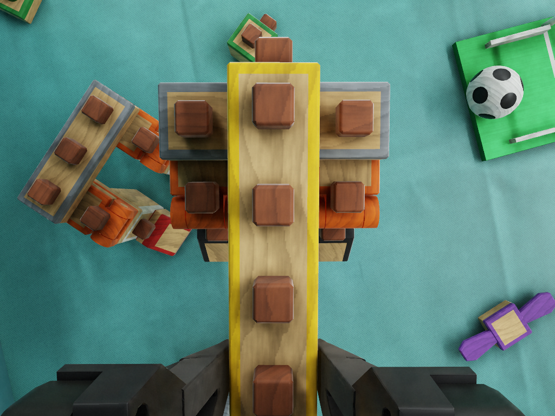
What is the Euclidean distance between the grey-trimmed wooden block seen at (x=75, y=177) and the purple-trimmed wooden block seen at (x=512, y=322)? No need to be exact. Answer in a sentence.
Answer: The segment joining the grey-trimmed wooden block seen at (x=75, y=177) and the purple-trimmed wooden block seen at (x=512, y=322) has a length of 38 centimeters.
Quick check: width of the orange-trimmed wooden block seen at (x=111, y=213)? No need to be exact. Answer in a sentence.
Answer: In reality, the orange-trimmed wooden block seen at (x=111, y=213) is 4 centimeters wide.
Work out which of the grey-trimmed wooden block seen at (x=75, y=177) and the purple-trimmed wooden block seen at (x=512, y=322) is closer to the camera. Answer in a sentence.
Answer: For the grey-trimmed wooden block seen at (x=75, y=177) versus the purple-trimmed wooden block seen at (x=512, y=322), closer to the camera is the grey-trimmed wooden block.
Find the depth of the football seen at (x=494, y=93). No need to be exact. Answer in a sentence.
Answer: Seen from the camera, the football seen at (x=494, y=93) lies at a depth of 35 centimeters.
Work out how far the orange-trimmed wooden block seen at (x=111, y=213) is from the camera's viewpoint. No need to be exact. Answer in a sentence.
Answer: The orange-trimmed wooden block seen at (x=111, y=213) lies at roughly 31 centimeters from the camera.
